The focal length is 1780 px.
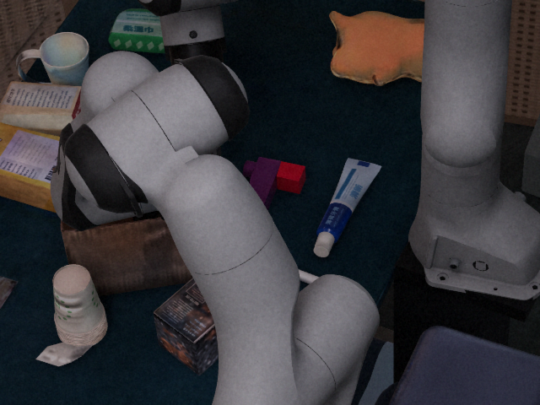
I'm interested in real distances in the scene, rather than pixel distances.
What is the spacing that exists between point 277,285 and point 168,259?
0.616 meters

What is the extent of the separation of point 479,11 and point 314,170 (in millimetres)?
618

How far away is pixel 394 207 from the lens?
2.694m

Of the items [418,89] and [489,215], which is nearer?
[489,215]

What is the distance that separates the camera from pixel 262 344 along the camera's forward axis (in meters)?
1.992

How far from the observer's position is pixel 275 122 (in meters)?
2.819

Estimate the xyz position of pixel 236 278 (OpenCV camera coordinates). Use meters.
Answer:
(-0.037, 0.083, 1.952)

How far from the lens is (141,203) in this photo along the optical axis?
2.353 metres

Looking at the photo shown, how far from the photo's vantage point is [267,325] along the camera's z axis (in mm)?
1986

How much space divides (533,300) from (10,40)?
4.716 feet

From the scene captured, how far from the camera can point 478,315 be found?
2614 millimetres

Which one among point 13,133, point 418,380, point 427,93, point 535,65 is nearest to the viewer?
point 427,93

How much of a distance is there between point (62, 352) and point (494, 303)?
62.4cm

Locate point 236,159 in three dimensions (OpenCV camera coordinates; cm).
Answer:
(-5.2, -6.8, 277.4)

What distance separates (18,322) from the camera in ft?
8.500

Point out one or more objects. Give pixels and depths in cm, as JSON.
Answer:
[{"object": "plush toy", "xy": [384, 53], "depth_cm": 278.3}, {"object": "white cylinder", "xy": [82, 299], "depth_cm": 248.6}]

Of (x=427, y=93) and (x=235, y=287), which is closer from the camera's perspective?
(x=235, y=287)

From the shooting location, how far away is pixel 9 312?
2604 mm
